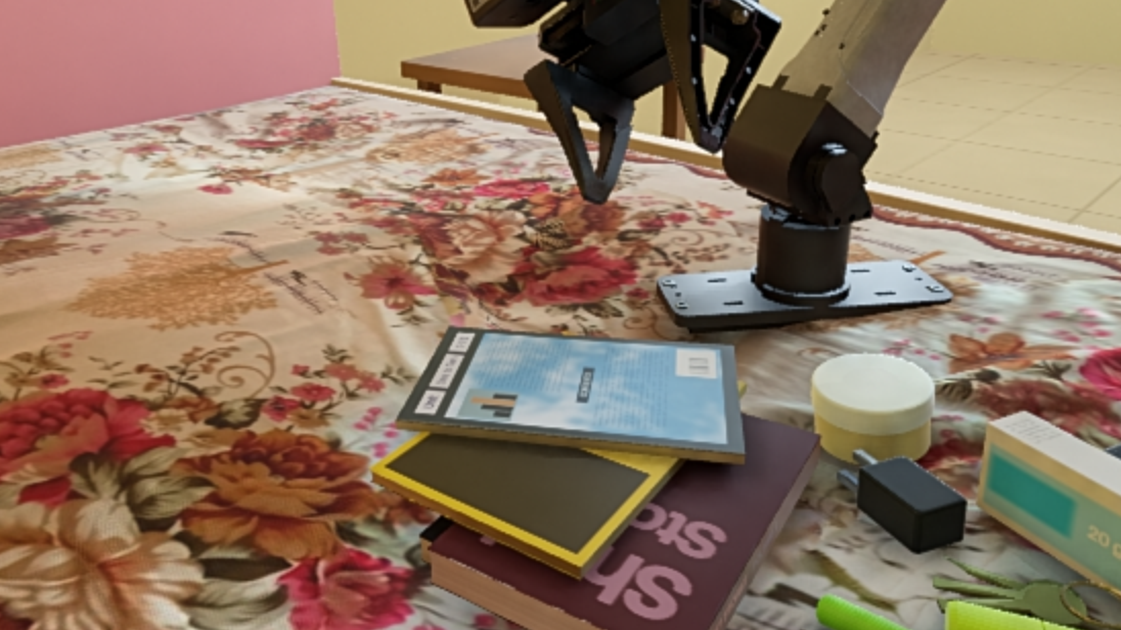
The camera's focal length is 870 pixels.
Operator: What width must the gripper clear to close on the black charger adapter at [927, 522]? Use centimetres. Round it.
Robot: 4
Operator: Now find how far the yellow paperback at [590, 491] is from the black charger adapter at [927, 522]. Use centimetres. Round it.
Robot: 16
